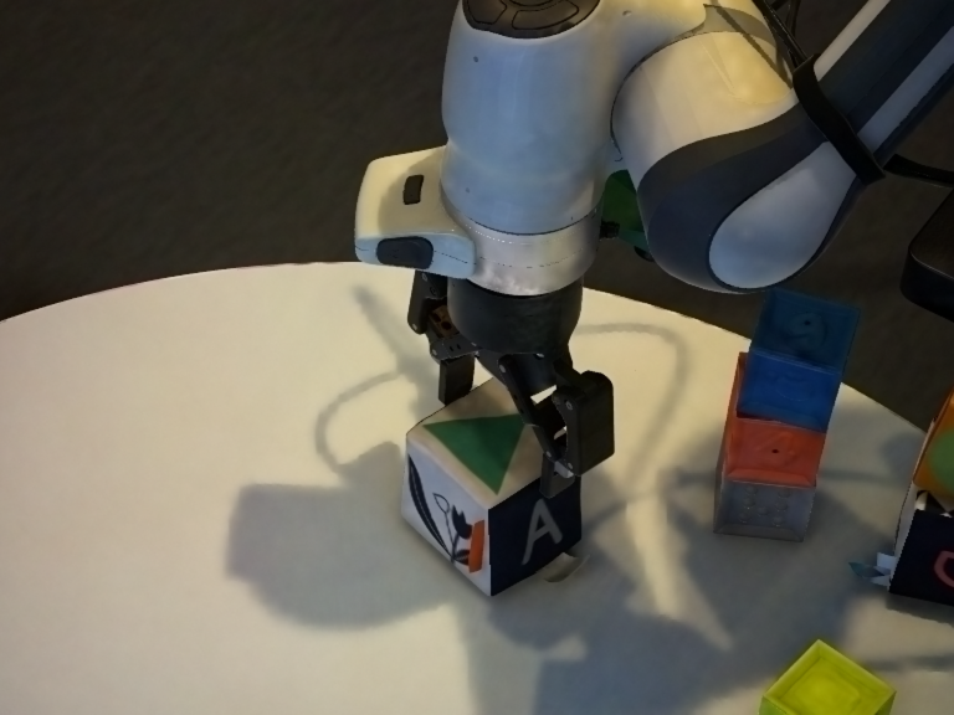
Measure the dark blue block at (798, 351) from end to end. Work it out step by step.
True size: about 7.5 cm
Edges: (781, 421), (813, 296)
Apparent size = sqrt((813 - 781)^2 + (421 - 296)^2) = 129 px
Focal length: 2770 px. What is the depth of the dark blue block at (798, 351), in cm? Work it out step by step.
Distance from the camera = focal length * true size / apparent size = 2770 * 7.5 / 129 = 161.0 cm
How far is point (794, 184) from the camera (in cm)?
133.8
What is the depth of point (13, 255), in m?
2.83
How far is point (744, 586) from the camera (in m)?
1.65
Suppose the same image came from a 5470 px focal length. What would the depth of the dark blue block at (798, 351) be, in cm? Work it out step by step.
Distance from the camera = focal length * true size / apparent size = 5470 * 7.5 / 129 = 318.0 cm
